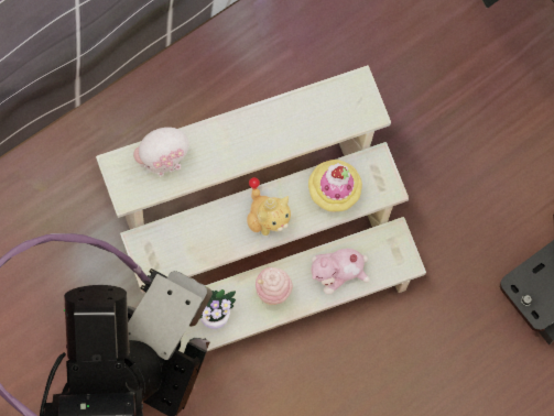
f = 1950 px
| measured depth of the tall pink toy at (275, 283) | 2.0 metres |
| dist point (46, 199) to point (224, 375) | 0.3 metres |
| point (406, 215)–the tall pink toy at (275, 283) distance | 0.2 metres |
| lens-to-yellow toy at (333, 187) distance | 2.0 metres |
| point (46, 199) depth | 2.1 metres |
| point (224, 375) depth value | 2.1 metres |
